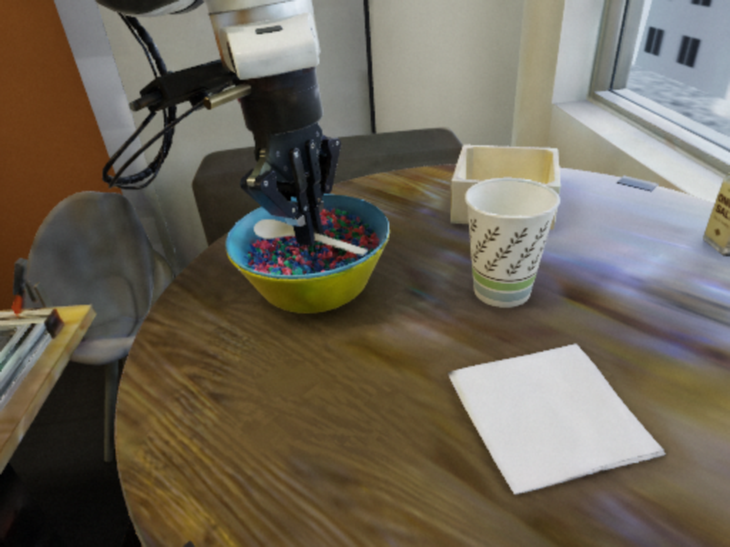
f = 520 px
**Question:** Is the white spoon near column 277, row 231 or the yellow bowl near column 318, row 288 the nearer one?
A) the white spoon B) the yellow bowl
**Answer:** B)

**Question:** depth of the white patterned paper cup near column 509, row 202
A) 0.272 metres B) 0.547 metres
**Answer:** B)

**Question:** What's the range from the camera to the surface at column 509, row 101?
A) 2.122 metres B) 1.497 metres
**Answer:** A)

